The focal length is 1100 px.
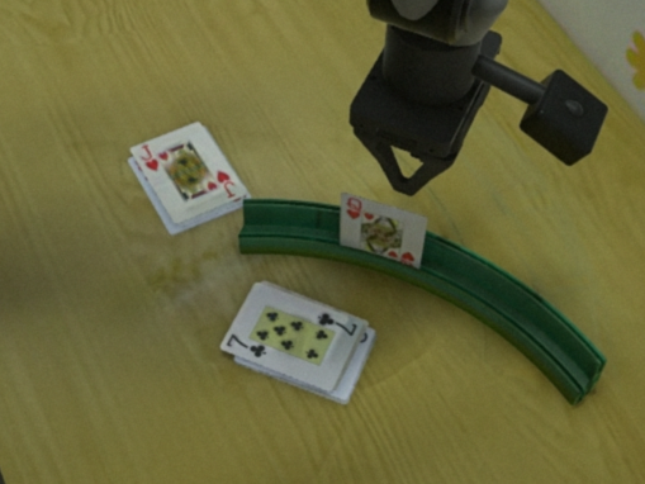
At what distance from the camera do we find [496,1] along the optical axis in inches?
22.38

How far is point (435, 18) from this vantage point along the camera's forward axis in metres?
0.565

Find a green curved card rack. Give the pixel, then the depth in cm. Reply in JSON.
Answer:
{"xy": [313, 237], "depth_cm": 83.2}

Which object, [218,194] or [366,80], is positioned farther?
[218,194]

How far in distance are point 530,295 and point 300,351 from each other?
0.167m

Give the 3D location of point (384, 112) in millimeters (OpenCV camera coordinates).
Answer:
(37, -78, 660)

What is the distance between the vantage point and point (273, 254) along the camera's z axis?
843 millimetres

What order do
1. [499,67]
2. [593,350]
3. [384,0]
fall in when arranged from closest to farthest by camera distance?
[384,0]
[499,67]
[593,350]

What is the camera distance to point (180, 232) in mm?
852

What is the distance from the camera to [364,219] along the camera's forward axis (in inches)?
31.04

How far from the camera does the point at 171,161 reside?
0.887 meters

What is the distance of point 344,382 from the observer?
2.552 ft

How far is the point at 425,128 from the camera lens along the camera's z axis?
65.3 centimetres

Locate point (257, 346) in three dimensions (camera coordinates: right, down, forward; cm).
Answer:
(-4.6, 7.5, 78.7)

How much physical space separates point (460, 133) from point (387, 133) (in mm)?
46

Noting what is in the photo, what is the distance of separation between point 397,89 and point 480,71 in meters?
0.051

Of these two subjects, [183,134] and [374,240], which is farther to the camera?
[183,134]

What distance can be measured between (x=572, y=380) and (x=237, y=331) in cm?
23.9
